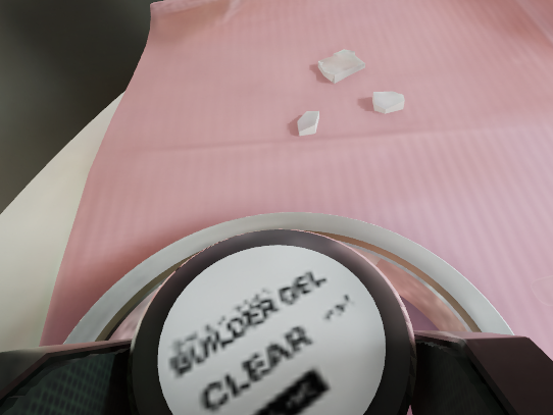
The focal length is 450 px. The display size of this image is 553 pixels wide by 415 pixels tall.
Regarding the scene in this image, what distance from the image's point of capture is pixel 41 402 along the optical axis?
1.75 inches

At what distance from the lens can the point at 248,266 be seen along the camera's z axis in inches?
2.55

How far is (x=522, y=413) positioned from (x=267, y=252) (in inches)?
1.59

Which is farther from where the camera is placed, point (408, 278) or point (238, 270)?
point (408, 278)

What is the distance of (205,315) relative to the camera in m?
0.060

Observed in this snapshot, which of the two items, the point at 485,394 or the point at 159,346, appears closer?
the point at 485,394

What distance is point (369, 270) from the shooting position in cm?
6.3

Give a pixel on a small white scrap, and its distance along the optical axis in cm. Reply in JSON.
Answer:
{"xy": [339, 63], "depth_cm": 16.7}

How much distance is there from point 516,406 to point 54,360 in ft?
0.144

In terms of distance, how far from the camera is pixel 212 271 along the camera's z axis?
0.212 ft

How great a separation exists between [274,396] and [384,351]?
0.014 m

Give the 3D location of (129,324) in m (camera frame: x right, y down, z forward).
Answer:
(-0.031, 0.025, 0.099)

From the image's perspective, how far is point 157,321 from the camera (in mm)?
61

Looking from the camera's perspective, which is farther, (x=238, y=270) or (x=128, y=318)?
(x=128, y=318)

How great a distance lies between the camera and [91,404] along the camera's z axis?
0.054m

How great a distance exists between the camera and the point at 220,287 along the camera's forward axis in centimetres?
6.3

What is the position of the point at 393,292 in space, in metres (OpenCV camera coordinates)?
(0.016, 0.012, 0.061)
